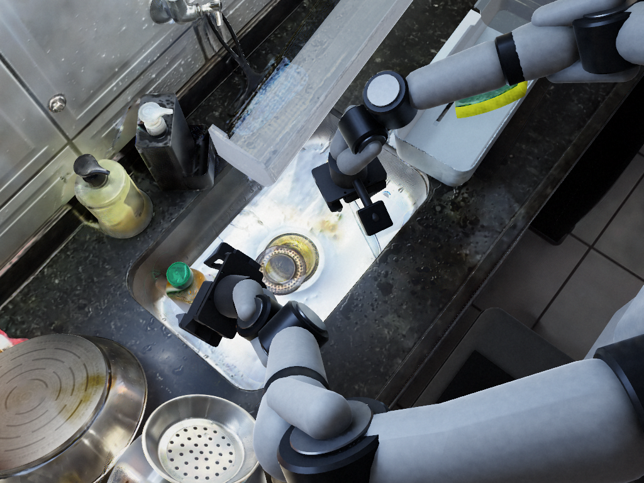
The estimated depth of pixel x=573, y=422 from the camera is 0.399 meters.
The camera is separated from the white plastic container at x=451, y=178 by 0.984 meters.
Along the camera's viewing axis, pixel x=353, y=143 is 0.900 meters out.
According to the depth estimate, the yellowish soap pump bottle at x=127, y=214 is 0.970 meters from the camera.
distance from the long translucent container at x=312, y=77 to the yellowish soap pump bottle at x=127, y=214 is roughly 0.380 meters
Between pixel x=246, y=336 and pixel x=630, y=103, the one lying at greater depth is pixel x=630, y=103.
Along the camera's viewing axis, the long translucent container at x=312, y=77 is 1.097 meters out.
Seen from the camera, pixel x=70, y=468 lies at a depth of 0.768 meters.
